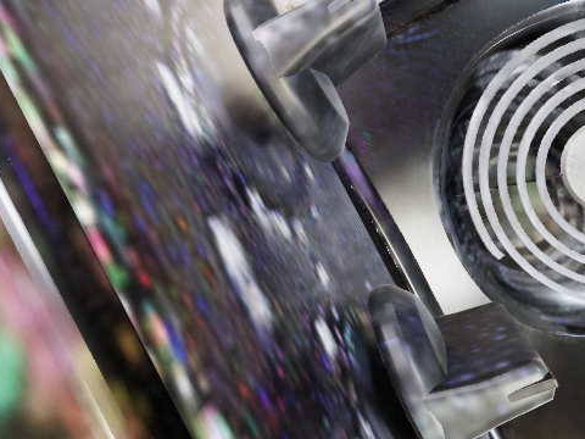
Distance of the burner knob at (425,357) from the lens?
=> 0.094 m
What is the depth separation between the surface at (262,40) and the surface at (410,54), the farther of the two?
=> 0.238 m
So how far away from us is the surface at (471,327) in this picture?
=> 0.113 m
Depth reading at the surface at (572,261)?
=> 0.355 m
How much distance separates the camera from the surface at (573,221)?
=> 0.359 m
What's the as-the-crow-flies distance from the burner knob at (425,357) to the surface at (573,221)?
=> 0.318 m
